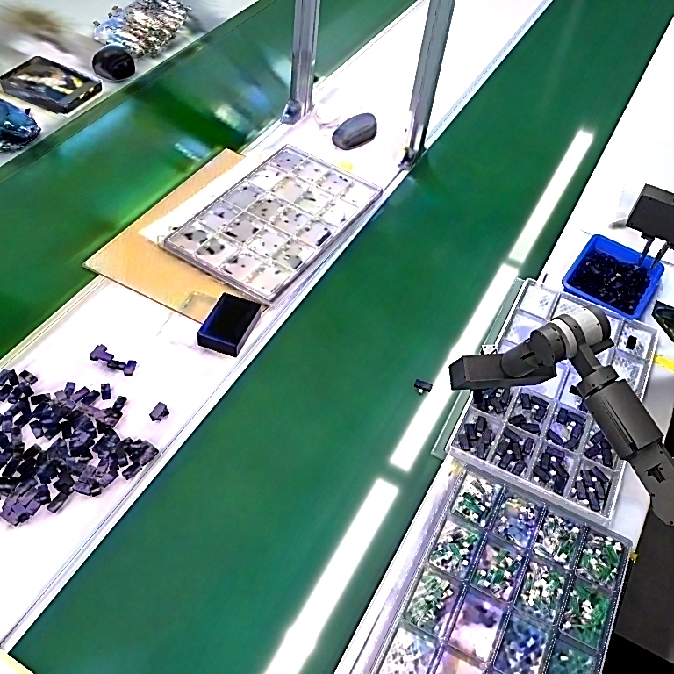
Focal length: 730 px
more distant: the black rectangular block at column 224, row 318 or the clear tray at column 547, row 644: black rectangular block
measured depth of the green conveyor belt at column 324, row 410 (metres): 1.35
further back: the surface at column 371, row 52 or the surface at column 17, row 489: surface at column 371, row 52
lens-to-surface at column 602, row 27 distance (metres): 2.54
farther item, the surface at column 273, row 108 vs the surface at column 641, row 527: surface at column 273, row 108
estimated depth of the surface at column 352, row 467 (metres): 1.27
